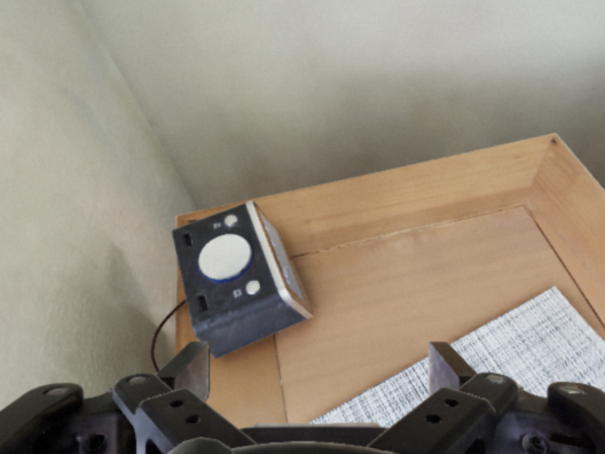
The real-world distance between the point at (363, 45) and the point at (480, 401) is approximately 58 cm.
The vector from the point at (549, 308) to the point at (295, 294) has a length of 20 cm.
Looking at the point at (549, 308) and the point at (368, 67), the camera sits closer to the point at (549, 308).
